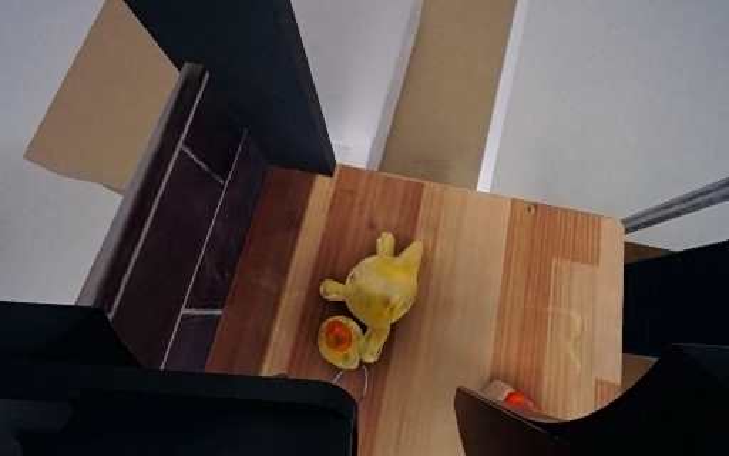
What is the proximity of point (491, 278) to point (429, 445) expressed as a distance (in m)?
0.105

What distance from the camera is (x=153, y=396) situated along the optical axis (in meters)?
0.036

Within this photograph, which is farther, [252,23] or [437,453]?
[437,453]

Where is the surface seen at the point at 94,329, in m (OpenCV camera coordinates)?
(-0.040, 0.015, 0.050)

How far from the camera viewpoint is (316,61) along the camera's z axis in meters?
0.281

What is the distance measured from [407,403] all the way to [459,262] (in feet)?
0.299

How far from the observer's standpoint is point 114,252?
123 millimetres

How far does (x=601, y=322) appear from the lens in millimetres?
208

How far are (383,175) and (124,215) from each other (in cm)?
15.4

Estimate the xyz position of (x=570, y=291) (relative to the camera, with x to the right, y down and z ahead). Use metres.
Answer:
(0.131, 0.040, 0.213)

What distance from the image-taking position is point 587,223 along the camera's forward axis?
0.225m

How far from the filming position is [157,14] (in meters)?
0.122

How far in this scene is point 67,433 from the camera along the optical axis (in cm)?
3.3

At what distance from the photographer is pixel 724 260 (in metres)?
0.436

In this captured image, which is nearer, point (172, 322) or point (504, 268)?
point (172, 322)

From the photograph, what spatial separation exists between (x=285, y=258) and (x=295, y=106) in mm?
101
